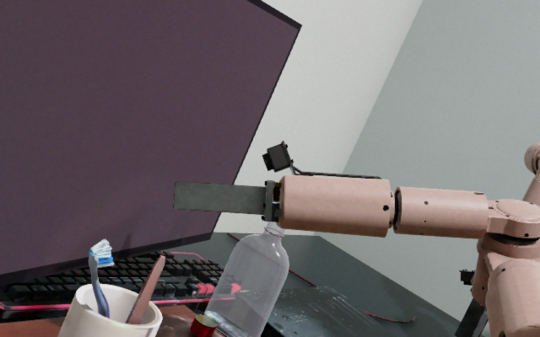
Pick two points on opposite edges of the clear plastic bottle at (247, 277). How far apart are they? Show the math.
Physical size ≈ 8.3 cm
Endpoints: (224, 267), (280, 292)
Apparent size = √((280 − 224)² + (292 − 267)²) = 61 px
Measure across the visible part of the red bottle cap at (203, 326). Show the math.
Physical size ≈ 2.9 cm
Endpoints: (193, 321), (214, 332)
Apparent size = √((214 − 193)² + (332 − 321)²) = 24 px
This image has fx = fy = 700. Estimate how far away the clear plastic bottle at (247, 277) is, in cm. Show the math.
Distance = focal length × physical size / apparent size = 700 × 8.3 / 61 = 95.2 cm
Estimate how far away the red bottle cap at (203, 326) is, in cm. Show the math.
Distance = focal length × physical size / apparent size = 700 × 2.9 / 24 = 84.6 cm
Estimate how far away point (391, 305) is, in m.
1.436
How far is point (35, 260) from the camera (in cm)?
62.8
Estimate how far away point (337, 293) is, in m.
1.230
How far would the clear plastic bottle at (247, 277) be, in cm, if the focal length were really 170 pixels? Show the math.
Distance = focal length × physical size / apparent size = 170 × 8.3 / 61 = 23.1 cm
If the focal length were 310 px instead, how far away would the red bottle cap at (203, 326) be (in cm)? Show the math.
Distance = focal length × physical size / apparent size = 310 × 2.9 / 24 = 37.5 cm
